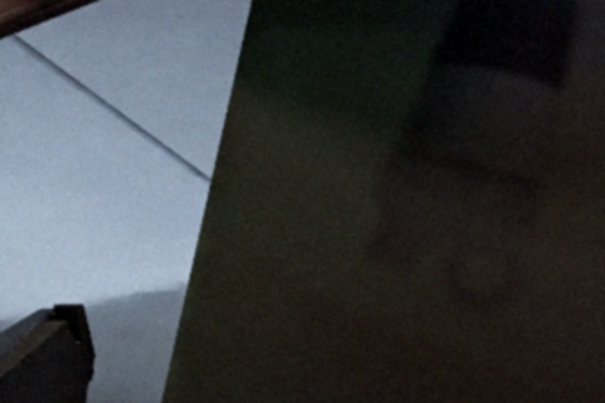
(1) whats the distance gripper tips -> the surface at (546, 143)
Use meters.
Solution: 0.030
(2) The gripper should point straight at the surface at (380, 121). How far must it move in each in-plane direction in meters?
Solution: 0.008 to the left, 0.019 up
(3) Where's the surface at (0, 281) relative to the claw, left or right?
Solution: left
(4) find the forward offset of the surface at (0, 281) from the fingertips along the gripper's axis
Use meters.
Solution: 0.157
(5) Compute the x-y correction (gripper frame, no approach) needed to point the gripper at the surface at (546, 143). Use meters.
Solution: 0.014 to the right, 0.018 up
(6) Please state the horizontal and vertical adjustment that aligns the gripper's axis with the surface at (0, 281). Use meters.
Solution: 0.164 to the left, 0.137 down
